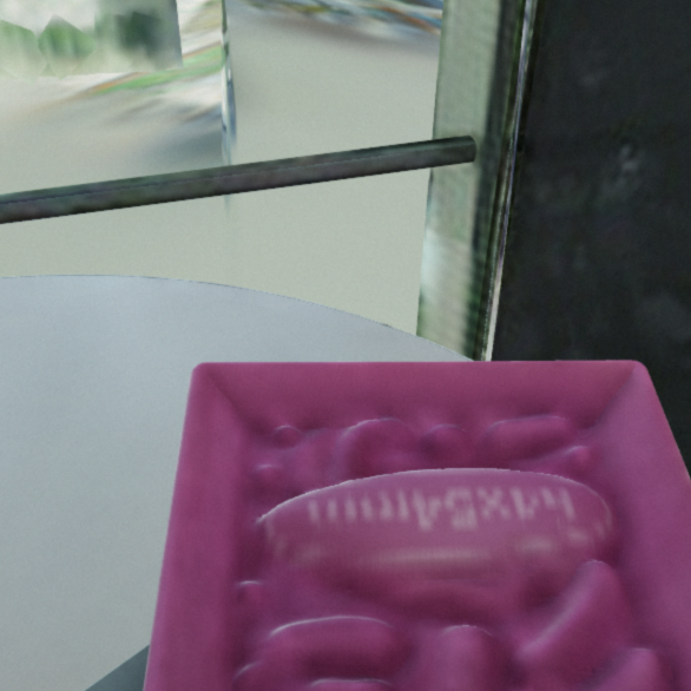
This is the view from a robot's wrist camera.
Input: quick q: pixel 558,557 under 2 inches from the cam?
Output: No
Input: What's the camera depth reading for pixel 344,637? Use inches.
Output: Approx. 3.2 inches
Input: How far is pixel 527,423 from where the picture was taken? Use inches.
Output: Approx. 4.1 inches
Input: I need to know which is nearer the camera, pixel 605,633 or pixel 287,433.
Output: Pixel 605,633
